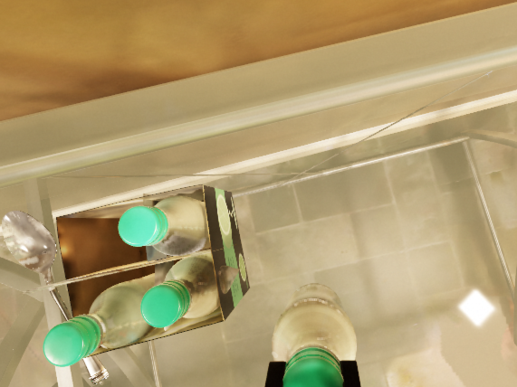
Q1. How far does the silver spoon near x=28, y=250 sit from the gripper fingertips in mm? Format: JSON
A1. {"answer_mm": 372}

Q2. Estimate the straight-line distance from the gripper tips to the bottle near x=326, y=323. (Unit: mm) Format: JSON
A2. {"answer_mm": 38}

